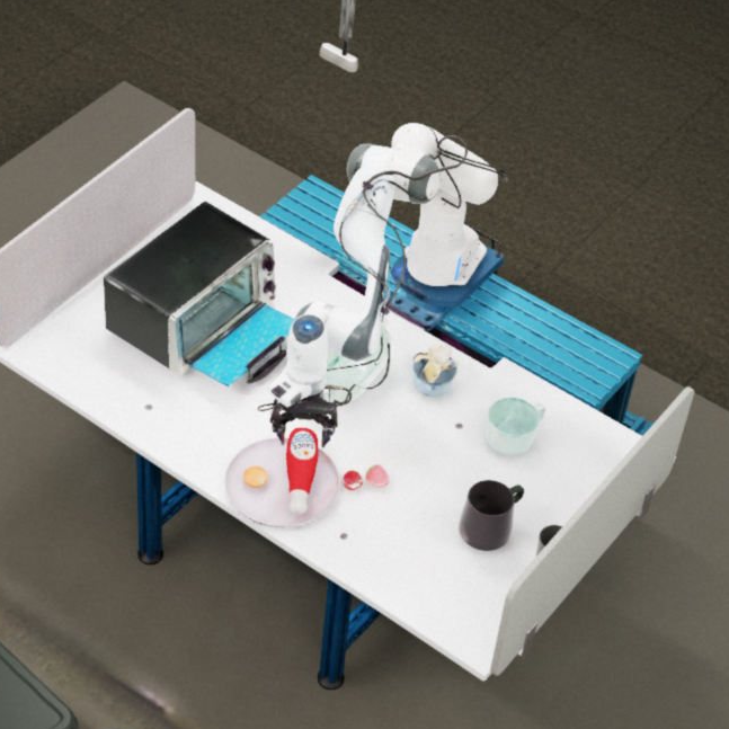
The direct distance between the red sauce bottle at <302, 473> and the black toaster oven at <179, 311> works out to 1.6 feet.
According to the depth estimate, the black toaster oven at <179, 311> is 14.5 feet from the camera.
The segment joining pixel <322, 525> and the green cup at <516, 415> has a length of 1.9 feet.
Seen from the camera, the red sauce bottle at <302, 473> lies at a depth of 14.0 feet.
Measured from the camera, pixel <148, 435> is 14.4 feet away.
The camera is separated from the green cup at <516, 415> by 14.7 feet.
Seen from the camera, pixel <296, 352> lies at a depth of 13.0 feet.
